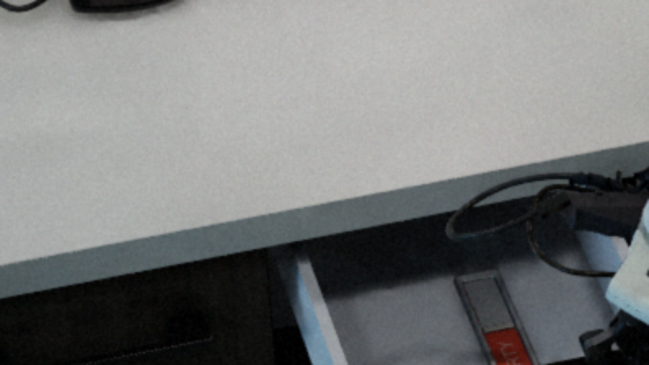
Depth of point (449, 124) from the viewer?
9.5 feet
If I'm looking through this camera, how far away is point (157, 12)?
10.0 feet
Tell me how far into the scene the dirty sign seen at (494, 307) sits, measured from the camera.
9.5 feet
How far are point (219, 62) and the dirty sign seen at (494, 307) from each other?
1.2 feet
